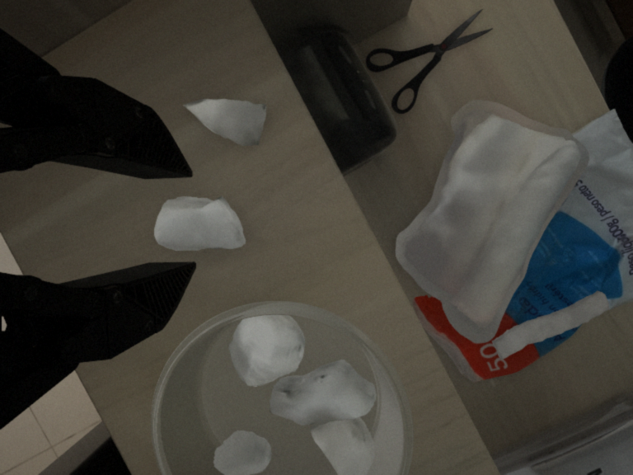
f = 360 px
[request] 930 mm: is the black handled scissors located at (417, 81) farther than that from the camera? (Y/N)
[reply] N.
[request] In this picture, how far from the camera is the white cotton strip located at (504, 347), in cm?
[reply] ~46.1 cm.
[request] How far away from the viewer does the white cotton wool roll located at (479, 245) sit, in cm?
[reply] ~44.6 cm.
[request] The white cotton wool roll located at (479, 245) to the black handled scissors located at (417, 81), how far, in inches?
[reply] ~9.1 in.
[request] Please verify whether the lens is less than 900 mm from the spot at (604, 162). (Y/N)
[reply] Y.
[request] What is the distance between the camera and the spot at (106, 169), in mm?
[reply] ~155 mm.
